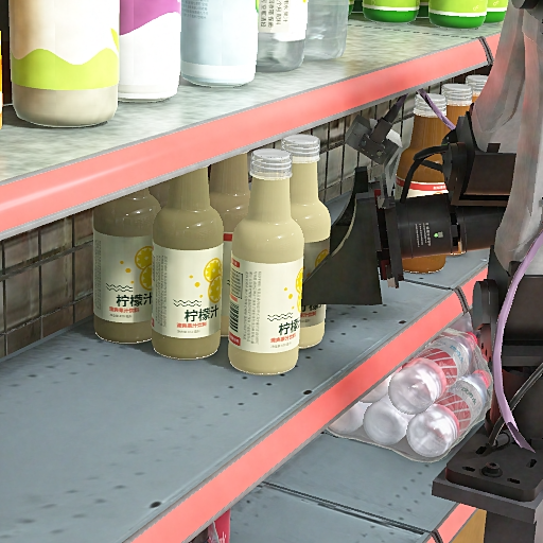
the lemon juice bottle at (257, 267) depth from viewpoint (centimetres): 108.0
the surface at (240, 519) to the surface at (305, 309) depth separation (centimetres): 31.2
the surface at (501, 39) to the lemon juice bottle at (257, 267) straight line (centimetres): 28.2
distance from camera to the surface at (382, 104) (centimetres): 200.4
3D distance between the surface at (305, 309) and the surface at (382, 104) (centimetres): 90.6
closest between the surface at (34, 223) and the surface at (501, 39): surface at (34, 223)
the surface at (121, 145) depth (from camera) (centimetres): 74.3
camera range to the surface at (478, 174) (centimetres): 107.1
